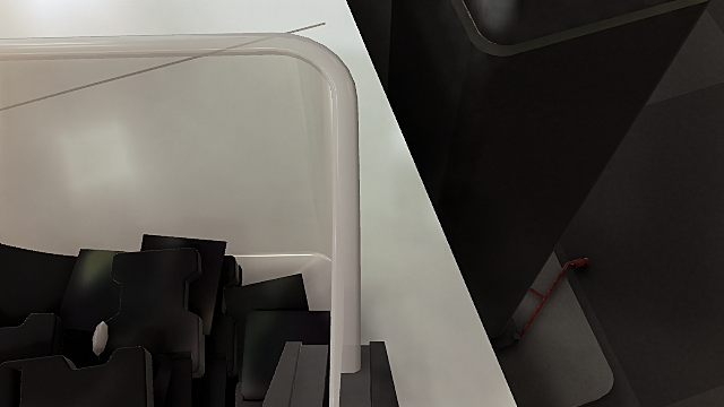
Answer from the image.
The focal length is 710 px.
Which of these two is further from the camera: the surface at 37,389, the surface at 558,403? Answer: the surface at 558,403
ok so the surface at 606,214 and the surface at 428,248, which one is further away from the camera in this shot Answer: the surface at 606,214
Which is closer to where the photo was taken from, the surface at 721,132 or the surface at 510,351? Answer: the surface at 510,351
